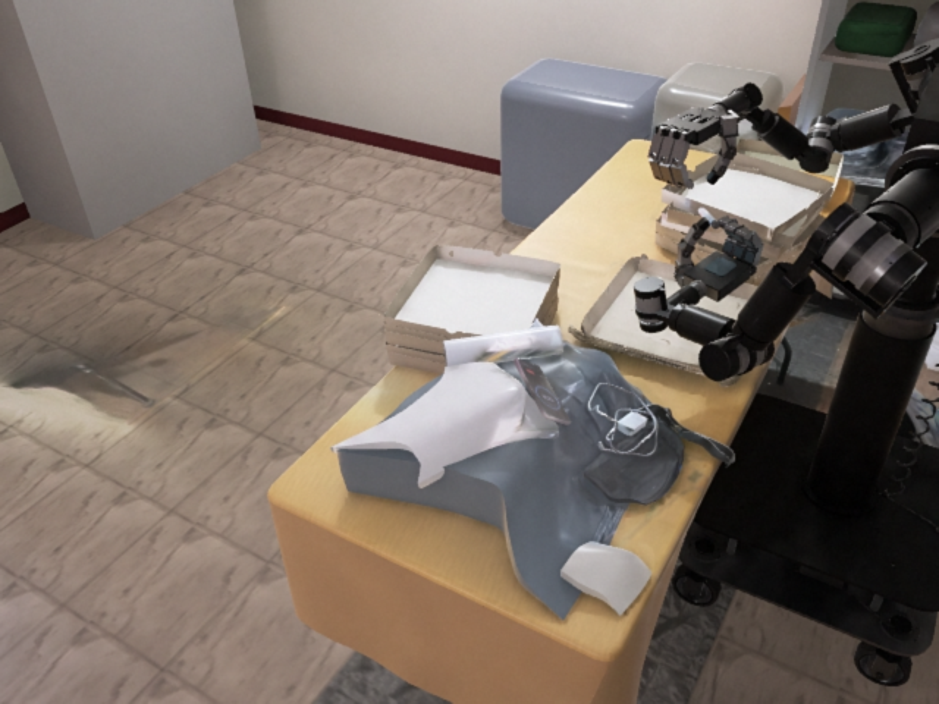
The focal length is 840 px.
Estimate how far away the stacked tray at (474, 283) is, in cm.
210.6
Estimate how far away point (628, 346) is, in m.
2.021
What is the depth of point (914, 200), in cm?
135.6
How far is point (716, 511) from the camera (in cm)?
211.1
